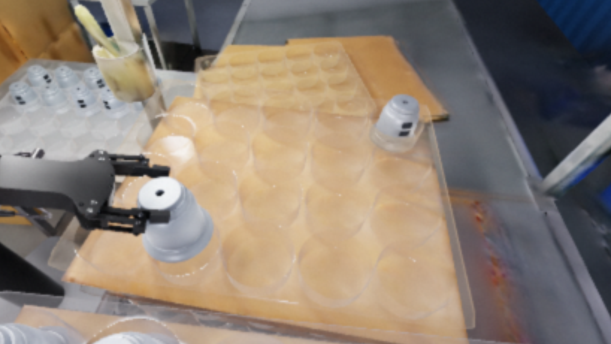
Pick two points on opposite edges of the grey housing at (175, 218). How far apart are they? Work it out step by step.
Real span ≈ 10.3 cm
Edges: (169, 178), (182, 261)
Span in the image = √((182 - 169)² + (261 - 178)²) = 84 px
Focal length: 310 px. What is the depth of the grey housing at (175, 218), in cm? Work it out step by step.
Depth = focal length × real span / span in the image = 310 × 10.3 / 84 = 38.0 cm
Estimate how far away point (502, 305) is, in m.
0.681
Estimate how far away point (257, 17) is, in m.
1.508
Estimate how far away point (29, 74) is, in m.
1.112
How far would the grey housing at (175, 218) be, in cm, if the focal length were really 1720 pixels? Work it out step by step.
Depth = focal length × real span / span in the image = 1720 × 10.3 / 84 = 210.9 cm
